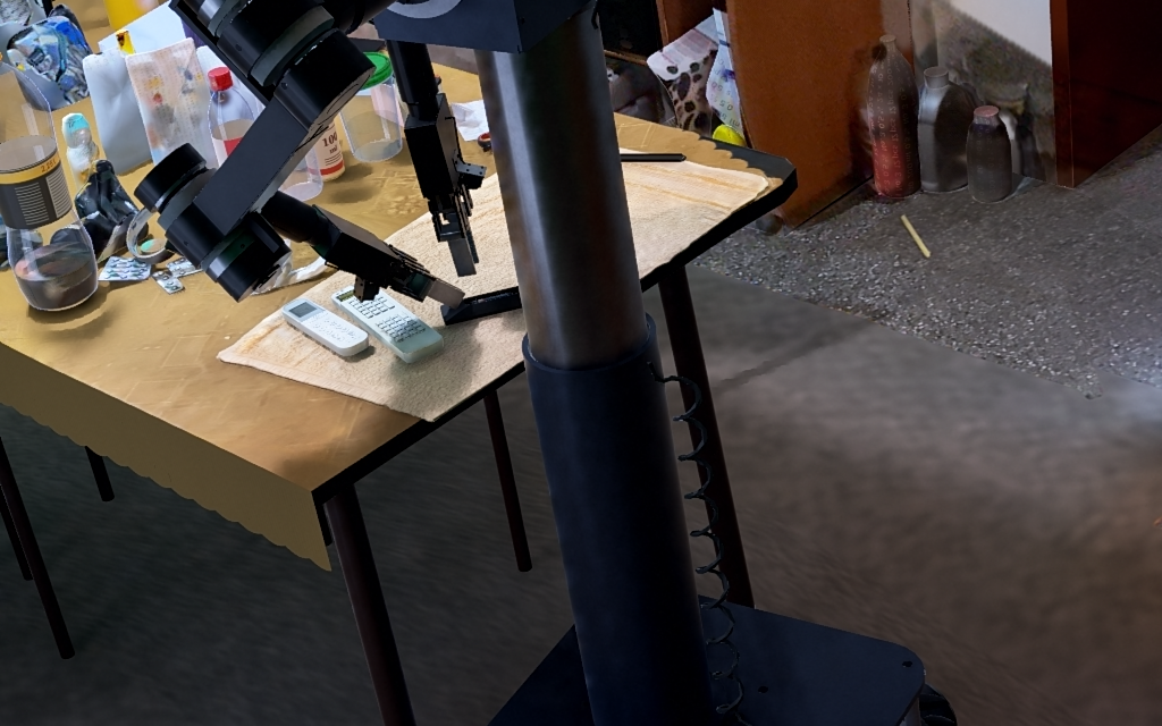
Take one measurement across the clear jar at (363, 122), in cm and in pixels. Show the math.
True span ≈ 7.8 cm
Edges: (343, 125), (398, 117)
Span in the image = sqrt((398 - 343)^2 + (125 - 117)^2) = 56 px
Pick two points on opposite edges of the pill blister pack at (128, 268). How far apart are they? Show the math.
True span ≈ 6.1 cm
Edges: (104, 268), (150, 268)
Span in the image = 150 - 104 = 46 px
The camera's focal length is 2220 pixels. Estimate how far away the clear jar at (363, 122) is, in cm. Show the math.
Distance = focal length * true span / span in the image = 2220 * 7.8 / 56 = 309.2 cm
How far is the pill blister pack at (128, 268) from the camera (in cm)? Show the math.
Distance = focal length * true span / span in the image = 2220 * 6.1 / 46 = 294.4 cm
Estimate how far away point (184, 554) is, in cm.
379.9
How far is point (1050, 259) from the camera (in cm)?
419.7
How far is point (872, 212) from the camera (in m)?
4.454
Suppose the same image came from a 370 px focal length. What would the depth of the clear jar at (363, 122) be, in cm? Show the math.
Distance = focal length * true span / span in the image = 370 * 7.8 / 56 = 51.5 cm
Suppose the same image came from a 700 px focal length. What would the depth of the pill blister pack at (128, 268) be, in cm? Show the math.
Distance = focal length * true span / span in the image = 700 * 6.1 / 46 = 92.8 cm
